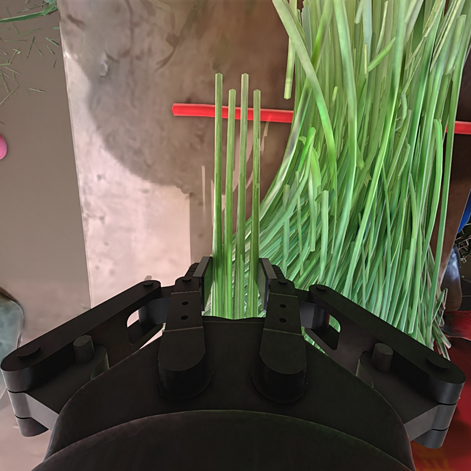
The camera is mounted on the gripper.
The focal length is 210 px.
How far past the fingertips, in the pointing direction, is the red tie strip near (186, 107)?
9.8 centimeters
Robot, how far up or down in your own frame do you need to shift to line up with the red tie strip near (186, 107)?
13.5 centimeters up
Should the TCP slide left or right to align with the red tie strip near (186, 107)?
left
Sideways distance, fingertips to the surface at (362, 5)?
8.2 centimeters to the right
